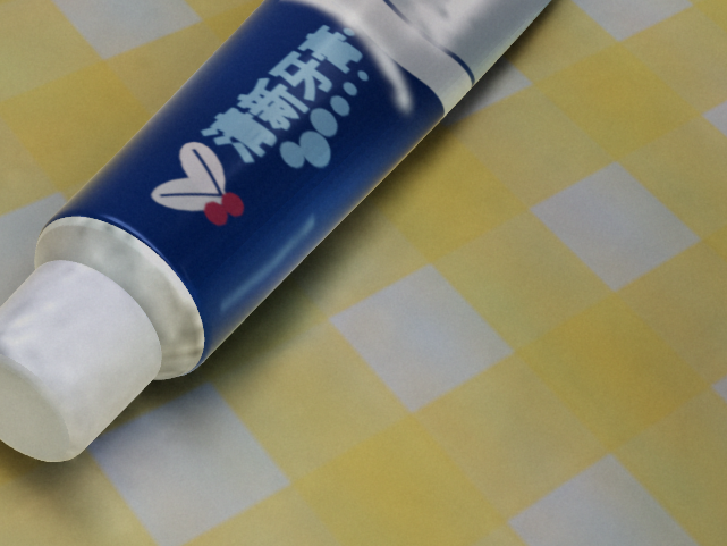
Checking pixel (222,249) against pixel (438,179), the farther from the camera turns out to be pixel (438,179).
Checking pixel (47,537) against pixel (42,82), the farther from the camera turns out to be pixel (42,82).
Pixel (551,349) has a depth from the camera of 30.4 cm.
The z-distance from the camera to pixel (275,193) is 28.2 cm.
